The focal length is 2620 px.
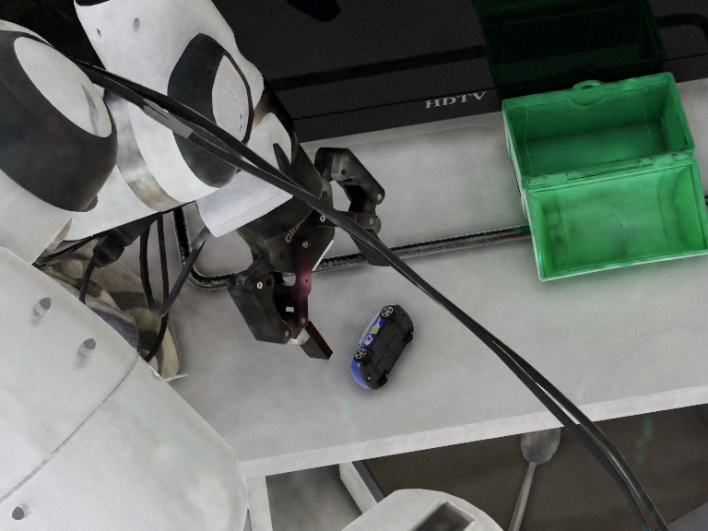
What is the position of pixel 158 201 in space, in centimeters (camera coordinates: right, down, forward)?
(-12.9, -4.2, 172.6)

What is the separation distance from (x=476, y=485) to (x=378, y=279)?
227 mm

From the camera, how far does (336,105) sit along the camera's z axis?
2.046 m

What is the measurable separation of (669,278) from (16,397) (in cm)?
89.5

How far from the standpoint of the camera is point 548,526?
2.154 metres

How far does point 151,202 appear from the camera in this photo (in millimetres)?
1726

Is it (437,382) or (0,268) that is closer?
(0,268)

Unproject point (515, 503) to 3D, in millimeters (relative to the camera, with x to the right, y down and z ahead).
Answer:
(134, 197, 2166)

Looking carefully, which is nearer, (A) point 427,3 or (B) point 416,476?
(A) point 427,3

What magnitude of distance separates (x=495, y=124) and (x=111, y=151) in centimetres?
82.5

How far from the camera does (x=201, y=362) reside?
2017 mm

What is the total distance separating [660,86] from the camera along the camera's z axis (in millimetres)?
2081

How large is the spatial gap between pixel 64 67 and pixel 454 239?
76.2 centimetres

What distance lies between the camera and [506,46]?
6.639 ft

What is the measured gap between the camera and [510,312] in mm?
2032

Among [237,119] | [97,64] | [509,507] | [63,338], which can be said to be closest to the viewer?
[63,338]

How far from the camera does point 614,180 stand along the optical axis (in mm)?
2037

